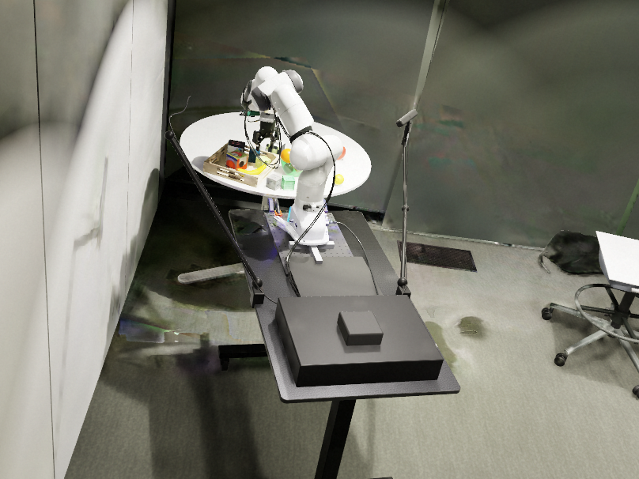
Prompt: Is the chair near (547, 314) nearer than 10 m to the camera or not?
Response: yes

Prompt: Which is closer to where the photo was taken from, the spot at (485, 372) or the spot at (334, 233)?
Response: spot at (334, 233)

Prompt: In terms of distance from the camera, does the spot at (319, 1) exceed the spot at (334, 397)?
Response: yes

